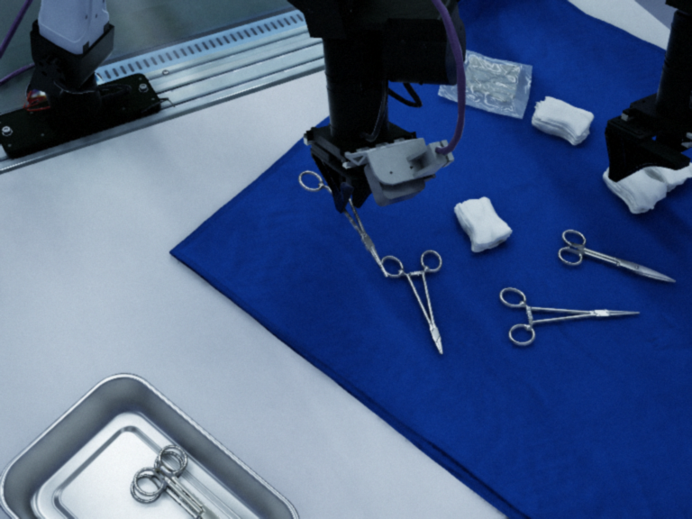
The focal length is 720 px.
Where along the depth axis is the clear bag located at <487, 86>, counting from the camera?
1002 mm or so.
Of the two, pixel <239, 22> and pixel <471, 273>, which one is farther back?
Pixel <239, 22>, it's more distant.
How far from the camera would you say the silver long clamp located at <585, 314> is?
The depth is 808 mm.
Distance of pixel <562, 441> from the lens?
Looks like 721 mm.
Not the pixel distance, the real one: how far is the clear bag located at <487, 86> from the silver long clamp located at <585, 314>?
Around 368 mm, point to point.
Which one is farther, camera-wise: pixel <254, 389> or pixel <478, 22>?
Pixel <478, 22> is deeper.
